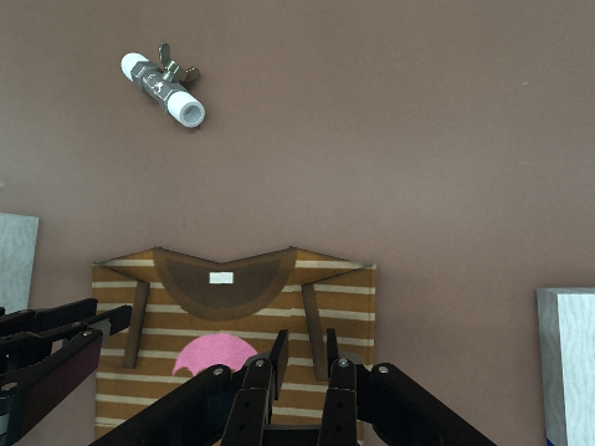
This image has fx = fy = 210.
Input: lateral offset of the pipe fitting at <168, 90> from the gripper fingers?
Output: I'd say 150 mm to the left.
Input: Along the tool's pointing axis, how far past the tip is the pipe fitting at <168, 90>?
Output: 60 mm in the pointing direction.
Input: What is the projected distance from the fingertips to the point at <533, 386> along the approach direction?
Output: That'd be 60 mm.
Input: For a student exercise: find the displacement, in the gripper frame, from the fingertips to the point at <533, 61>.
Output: To get to the point at <533, 61>: 225 mm to the right, 251 mm up and 58 mm forward.
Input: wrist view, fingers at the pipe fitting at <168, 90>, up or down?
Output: Shift up, then it points at the pipe fitting at <168, 90>.
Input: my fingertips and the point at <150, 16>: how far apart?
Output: 416 mm from the fingertips.
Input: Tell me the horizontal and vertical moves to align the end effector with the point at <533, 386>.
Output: Move 215 mm to the right and 71 mm down.
